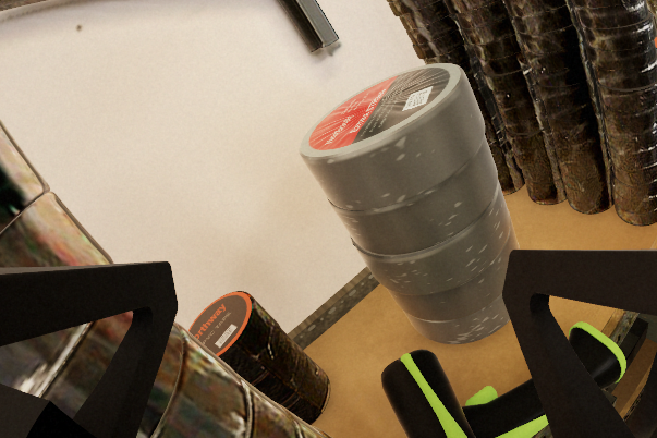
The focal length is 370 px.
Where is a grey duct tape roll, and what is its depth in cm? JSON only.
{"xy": [382, 130], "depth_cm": 23.8}
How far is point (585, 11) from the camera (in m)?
0.224
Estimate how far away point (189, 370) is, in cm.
15.5
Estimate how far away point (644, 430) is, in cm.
51.8
